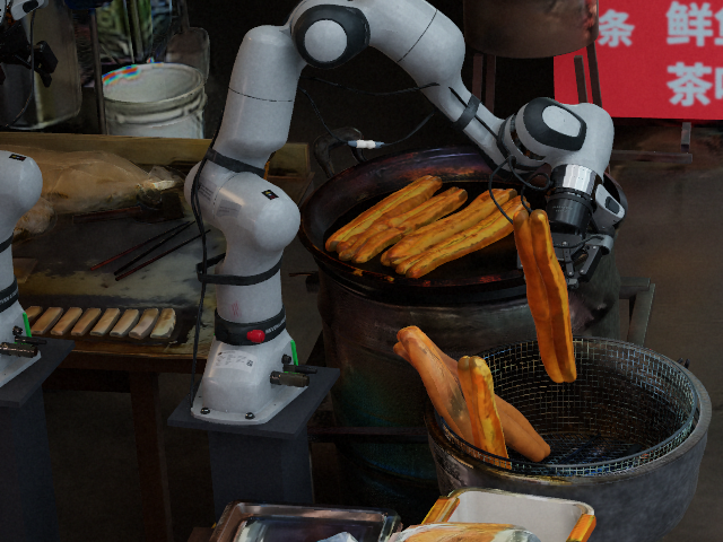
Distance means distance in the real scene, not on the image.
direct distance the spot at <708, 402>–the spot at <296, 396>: 0.69 metres.
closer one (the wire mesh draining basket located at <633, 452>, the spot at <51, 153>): The wire mesh draining basket located at <633, 452>.
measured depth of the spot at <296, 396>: 4.51 metres.
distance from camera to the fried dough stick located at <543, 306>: 4.28 metres.
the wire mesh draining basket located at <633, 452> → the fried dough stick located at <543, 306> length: 0.47 metres.
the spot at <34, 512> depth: 4.76 metres.
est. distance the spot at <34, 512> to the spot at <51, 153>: 1.04 metres.
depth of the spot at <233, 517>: 4.41 metres.
